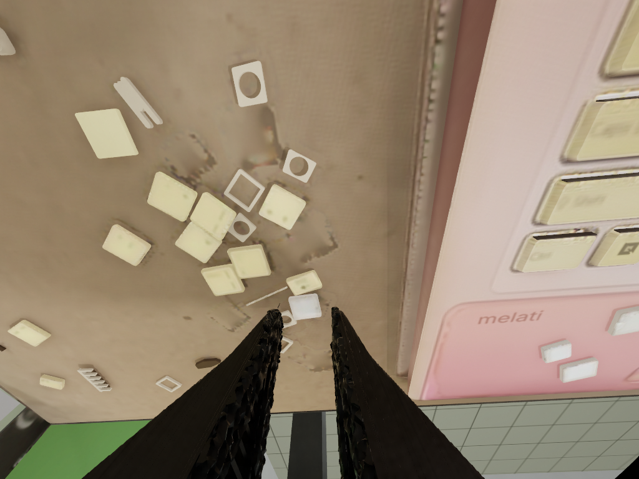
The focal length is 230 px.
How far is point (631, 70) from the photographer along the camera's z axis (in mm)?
50

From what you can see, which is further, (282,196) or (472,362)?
(472,362)

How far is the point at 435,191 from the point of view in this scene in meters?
0.085

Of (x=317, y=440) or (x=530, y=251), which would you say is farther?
(x=317, y=440)

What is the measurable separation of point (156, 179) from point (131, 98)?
25mm

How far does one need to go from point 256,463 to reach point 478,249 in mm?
97

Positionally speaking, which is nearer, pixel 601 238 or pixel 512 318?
pixel 601 238

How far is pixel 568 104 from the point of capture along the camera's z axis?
0.180 ft

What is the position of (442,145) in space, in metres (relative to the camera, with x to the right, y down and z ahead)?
(0.042, -0.032, 0.077)

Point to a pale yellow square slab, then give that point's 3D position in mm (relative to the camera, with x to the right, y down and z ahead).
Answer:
(110, 141), at (-70, -33, 76)

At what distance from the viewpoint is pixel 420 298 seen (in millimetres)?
108

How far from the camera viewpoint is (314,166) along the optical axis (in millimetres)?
80

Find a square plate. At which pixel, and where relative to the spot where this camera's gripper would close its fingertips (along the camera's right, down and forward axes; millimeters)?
(294, 154), offset (-3, -65, -25)

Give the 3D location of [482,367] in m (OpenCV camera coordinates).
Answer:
(0.083, 0.065, 0.115)

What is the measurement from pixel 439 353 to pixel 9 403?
0.275 m

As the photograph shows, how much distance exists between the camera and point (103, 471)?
0.037 metres

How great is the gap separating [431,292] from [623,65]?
74 millimetres

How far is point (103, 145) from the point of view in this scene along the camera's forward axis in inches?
3.01

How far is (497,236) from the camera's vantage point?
74 mm
